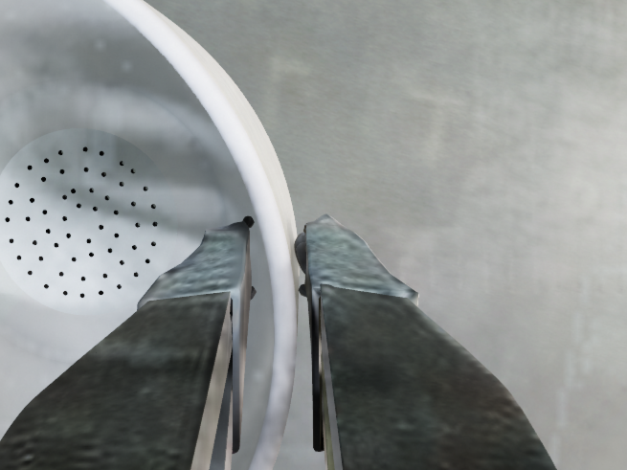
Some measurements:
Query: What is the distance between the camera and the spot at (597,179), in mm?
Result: roughly 304 millimetres
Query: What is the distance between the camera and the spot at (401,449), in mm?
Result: roughly 94 millimetres
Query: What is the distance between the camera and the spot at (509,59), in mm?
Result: roughly 294 millimetres
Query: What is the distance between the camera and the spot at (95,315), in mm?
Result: roughly 253 millimetres
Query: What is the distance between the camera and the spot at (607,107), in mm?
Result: roughly 301 millimetres
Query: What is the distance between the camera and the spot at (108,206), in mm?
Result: roughly 248 millimetres
